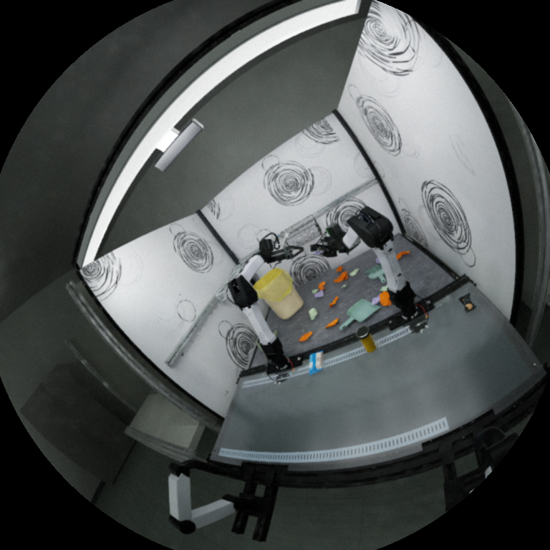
Q: From this vantage point, how far off is the beige trash bin at 291,301, in mm? Return JSON.
A: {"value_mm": 1231}
Q: How much distance lies between the green dustpan at 356,312 and the beige trash bin at 291,301, point to point, in mm? Return JSON.
A: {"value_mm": 445}
Q: What's the range from the camera to pixel 351,99, in mm? Return JSON.
A: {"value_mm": 659}
Q: the depth at the green dustpan at 356,312, in mm? Return JSON.
A: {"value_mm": 894}
